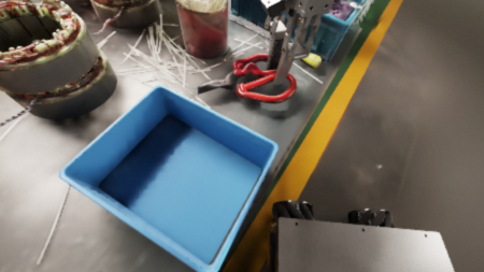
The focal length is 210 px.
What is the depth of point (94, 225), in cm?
24.2
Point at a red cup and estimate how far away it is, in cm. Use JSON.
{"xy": [204, 41], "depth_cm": 38.4}
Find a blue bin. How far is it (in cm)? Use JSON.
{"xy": [162, 195], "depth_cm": 26.8}
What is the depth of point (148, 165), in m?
0.284
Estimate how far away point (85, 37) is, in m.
0.269
